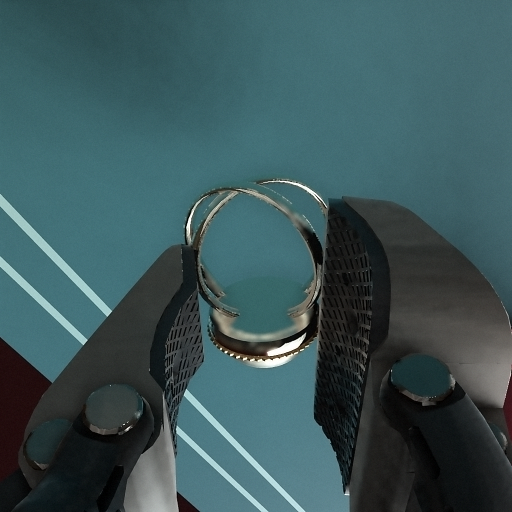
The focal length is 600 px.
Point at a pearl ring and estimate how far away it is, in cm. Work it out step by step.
Location: (264, 315)
Edge pixels: (245, 364), (258, 174)
Apparent size = √((258 - 245)² + (364 - 174)²) = 190 px
Real size ≈ 3.9 cm
Depth = focal length × real size / apparent size = 600 × 3.9 / 190 = 12.3 cm
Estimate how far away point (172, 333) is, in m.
0.103
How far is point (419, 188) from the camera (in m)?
0.162
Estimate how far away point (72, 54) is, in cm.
13.8
